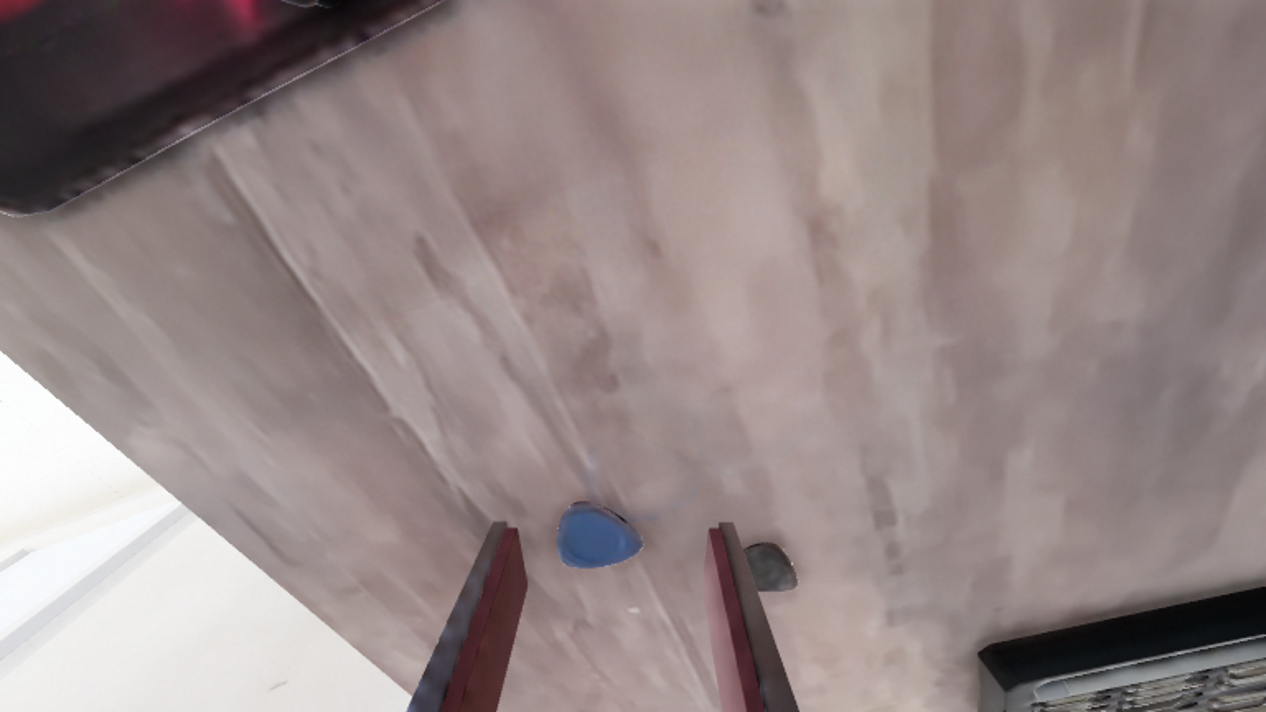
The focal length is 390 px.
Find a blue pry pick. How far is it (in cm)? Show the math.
Position in the image: (581, 524)
Edges: (557, 534), (641, 534)
Size in pixels = 641 - 557 = 84 px
Physical size: about 2.8 cm
Distance = focal length * physical size / size in pixels = 390 * 2.8 / 84 = 13.0 cm
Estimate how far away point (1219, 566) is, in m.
0.151
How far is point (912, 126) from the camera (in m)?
0.085
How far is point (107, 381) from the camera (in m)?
0.106
